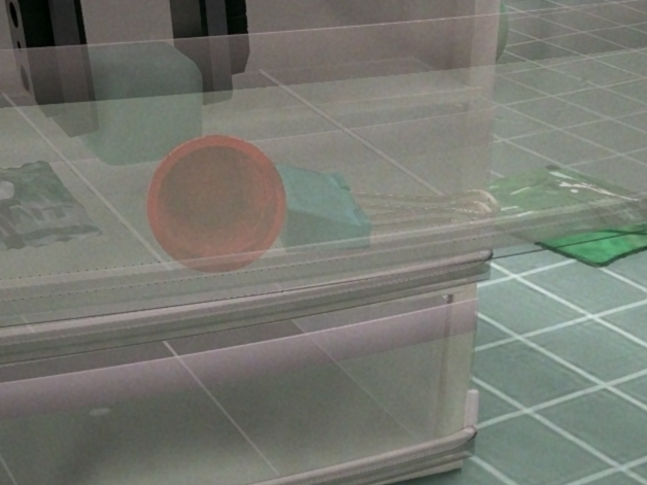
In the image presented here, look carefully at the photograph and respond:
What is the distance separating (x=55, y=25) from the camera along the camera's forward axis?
38.7 cm

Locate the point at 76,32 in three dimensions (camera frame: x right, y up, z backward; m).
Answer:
(-0.058, 0.049, -0.389)

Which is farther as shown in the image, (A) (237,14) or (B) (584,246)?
(B) (584,246)

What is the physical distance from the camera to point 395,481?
544 millimetres

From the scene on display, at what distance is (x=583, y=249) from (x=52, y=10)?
0.396 m

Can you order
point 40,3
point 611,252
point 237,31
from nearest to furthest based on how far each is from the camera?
point 40,3, point 237,31, point 611,252

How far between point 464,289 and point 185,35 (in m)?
0.154

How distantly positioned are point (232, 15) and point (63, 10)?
0.148ft

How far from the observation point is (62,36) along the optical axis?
0.387 m

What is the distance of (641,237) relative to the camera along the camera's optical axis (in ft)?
2.466

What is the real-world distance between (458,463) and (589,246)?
0.691ft

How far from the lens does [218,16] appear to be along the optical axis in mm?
403

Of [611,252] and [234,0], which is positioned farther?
[611,252]

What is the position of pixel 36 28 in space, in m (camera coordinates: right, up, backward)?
(-0.067, 0.050, -0.388)

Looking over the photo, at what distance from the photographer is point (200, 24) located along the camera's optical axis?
40.2 cm

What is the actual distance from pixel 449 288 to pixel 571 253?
219 millimetres

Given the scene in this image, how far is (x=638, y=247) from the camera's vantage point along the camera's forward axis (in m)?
0.742

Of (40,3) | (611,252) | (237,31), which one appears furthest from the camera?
(611,252)

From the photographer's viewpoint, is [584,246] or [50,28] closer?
[50,28]

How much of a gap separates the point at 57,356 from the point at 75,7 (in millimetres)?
124

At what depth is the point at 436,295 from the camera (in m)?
0.523

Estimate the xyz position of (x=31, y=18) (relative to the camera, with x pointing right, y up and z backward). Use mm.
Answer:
(-68, 52, -387)

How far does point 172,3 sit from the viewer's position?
41.8 centimetres
